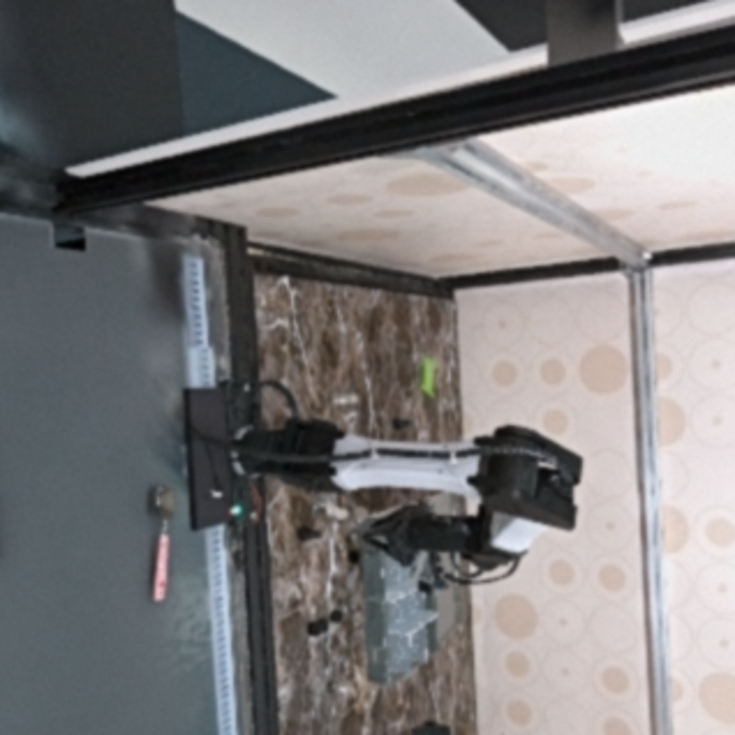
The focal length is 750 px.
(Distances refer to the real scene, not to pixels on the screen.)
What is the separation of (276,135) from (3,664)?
566mm

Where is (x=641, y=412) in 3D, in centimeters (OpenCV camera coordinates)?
(56.3, 9.4, 149.0)

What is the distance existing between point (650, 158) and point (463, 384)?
97.0 cm

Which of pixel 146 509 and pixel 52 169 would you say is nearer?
pixel 52 169

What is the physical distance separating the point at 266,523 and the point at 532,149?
2.105ft

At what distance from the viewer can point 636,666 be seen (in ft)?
5.036

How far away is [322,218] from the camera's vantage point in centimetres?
105.3

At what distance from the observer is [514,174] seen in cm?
81.4

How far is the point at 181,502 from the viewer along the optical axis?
3.100 ft

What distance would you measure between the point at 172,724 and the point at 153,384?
16.35 inches

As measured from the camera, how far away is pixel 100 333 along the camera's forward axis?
85.8 cm

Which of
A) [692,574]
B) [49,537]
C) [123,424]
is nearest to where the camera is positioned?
[49,537]

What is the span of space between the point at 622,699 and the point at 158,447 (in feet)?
3.925

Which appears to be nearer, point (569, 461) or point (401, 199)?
point (569, 461)

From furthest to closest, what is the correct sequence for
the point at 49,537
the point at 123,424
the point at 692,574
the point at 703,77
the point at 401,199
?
the point at 692,574 > the point at 401,199 > the point at 123,424 > the point at 49,537 > the point at 703,77

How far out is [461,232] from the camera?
1.202 metres

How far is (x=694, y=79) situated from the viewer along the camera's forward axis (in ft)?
1.609

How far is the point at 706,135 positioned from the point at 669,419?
0.885 m

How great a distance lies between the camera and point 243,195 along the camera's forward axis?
35.73 inches

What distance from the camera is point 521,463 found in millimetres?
858

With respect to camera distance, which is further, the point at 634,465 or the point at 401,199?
the point at 634,465

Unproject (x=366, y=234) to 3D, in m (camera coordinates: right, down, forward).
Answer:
(0.003, -0.206, 1.188)

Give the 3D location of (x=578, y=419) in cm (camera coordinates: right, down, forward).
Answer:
(46.5, 11.5, 159.7)
